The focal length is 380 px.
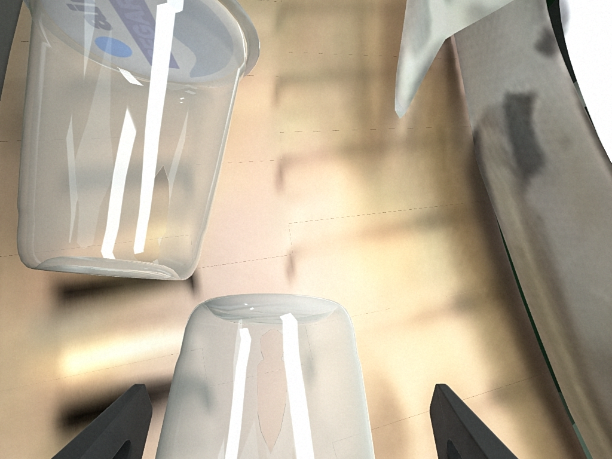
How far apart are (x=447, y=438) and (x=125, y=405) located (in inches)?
3.58

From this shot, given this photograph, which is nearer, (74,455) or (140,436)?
(74,455)

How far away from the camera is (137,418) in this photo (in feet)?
0.365

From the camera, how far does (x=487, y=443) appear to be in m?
0.089

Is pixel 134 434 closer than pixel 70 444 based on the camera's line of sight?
No

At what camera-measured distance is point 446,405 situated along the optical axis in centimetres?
10.7

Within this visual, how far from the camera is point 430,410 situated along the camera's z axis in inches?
4.76

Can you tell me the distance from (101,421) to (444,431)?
9.4 centimetres

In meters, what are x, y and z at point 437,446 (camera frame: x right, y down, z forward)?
(0.040, 0.066, 0.115)

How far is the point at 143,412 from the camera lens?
115 mm

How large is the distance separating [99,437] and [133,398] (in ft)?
0.056

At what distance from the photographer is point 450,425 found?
10.4 centimetres

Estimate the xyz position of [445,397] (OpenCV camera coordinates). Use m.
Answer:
(0.040, 0.048, 0.108)

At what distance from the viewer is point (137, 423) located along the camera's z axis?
0.111 m

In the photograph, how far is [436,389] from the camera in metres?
0.116

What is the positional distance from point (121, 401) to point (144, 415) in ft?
0.045
